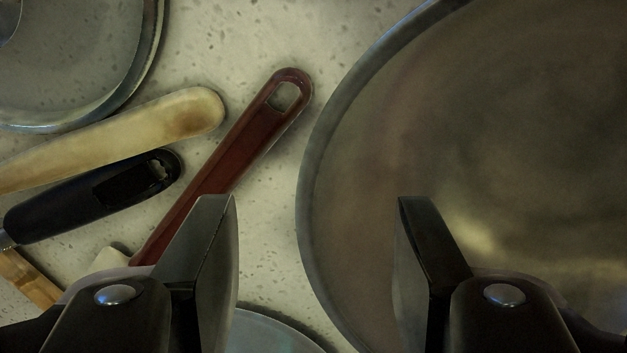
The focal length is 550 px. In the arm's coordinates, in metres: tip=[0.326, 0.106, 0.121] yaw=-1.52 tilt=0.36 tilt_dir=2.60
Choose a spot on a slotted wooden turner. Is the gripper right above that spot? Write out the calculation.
Slotted wooden turner: at (18, 176)
Going straight down, the gripper lands at: (357, 94)
Error right in the image ≈ -0.182 m
Error up in the image ≈ -0.089 m
Image right, in the arm's axes = (cos(yaw), sin(yaw)) = (cos(-1.52), sin(-1.52)) = (0.051, -0.999)
Image up, in the arm's axes = (-sin(yaw), cos(yaw)) = (0.999, 0.051)
Move = error right · image right + error up · image up = -0.182 · (0.051, -0.999) + (-0.089) · (0.999, 0.051) = (-0.098, 0.177) m
Goal = tip + move = (0.326, 0.106) + (-0.098, 0.177) = (0.228, 0.283) m
Distance to move = √((-0.098)² + 0.177²) = 0.202 m
Lined up (within 0.02 m)? 0.202 ≥ 0.02, so no
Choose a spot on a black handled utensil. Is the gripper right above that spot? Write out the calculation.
Black handled utensil: at (93, 195)
Going straight down, the gripper lands at: (357, 94)
Error right in the image ≈ -0.141 m
Error up in the image ≈ -0.096 m
Image right, in the arm's axes = (cos(yaw), sin(yaw)) = (cos(-1.52), sin(-1.52)) = (0.051, -0.999)
Image up, in the arm's axes = (-sin(yaw), cos(yaw)) = (0.999, 0.051)
Move = error right · image right + error up · image up = -0.141 · (0.051, -0.999) + (-0.096) · (0.999, 0.051) = (-0.103, 0.136) m
Goal = tip + move = (0.326, 0.106) + (-0.103, 0.136) = (0.223, 0.242) m
Distance to move = √((-0.103)² + 0.136²) = 0.171 m
Lined up (within 0.02 m)? 0.171 ≥ 0.02, so no
